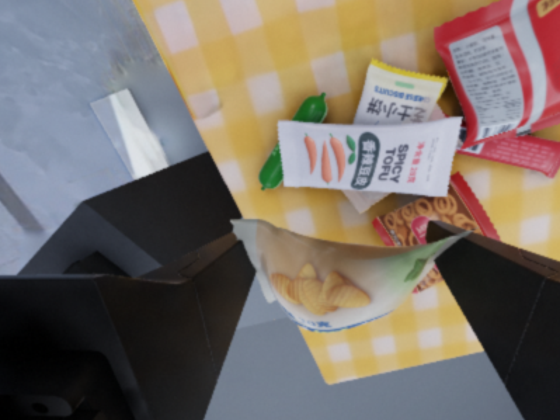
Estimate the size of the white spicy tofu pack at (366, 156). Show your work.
Actual size ≈ 12.9 cm
Edge pixels: (281, 156), (452, 156)
Apparent size = 452 - 281 = 171 px
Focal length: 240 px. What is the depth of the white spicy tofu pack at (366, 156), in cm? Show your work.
Depth = focal length × actual size / apparent size = 240 × 12.9 / 171 = 18.1 cm
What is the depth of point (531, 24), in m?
0.148
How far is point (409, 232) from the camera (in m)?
0.198
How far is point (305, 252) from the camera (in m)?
0.095
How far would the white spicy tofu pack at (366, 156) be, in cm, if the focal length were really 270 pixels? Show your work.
Depth = focal length × actual size / apparent size = 270 × 12.9 / 171 = 20.4 cm
